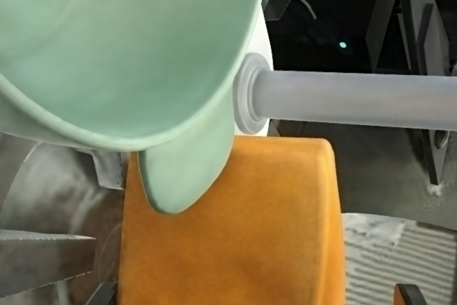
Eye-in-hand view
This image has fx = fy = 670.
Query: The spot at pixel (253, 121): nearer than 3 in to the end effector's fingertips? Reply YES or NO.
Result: NO
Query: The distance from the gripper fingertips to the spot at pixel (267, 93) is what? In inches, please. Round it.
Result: 6 in
